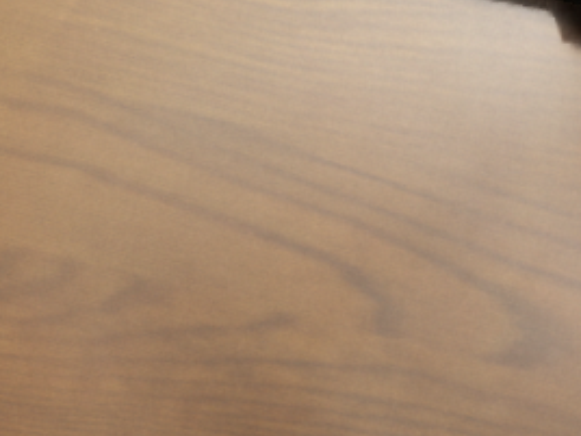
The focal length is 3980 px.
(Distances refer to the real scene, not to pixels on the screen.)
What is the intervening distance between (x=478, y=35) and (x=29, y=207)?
25.1 cm

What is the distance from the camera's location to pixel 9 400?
76.83 inches

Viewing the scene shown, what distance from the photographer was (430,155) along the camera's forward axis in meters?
2.023

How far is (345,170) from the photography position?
2017 millimetres

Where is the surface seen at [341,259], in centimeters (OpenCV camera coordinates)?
(2.6, 2.1, 199.4)

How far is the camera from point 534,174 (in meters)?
2.021

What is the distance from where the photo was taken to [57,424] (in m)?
1.947

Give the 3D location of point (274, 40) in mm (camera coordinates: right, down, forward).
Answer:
(-8, -91, 2048)

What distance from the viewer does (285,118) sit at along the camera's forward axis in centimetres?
202.8

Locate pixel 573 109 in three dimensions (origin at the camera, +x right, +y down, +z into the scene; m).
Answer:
(0.145, -0.056, 2.039)

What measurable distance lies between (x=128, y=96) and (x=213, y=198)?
71 mm

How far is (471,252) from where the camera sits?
2.000m

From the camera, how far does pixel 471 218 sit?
6.589 ft

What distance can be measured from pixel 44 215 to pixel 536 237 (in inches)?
9.75

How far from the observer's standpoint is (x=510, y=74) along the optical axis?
6.712 ft
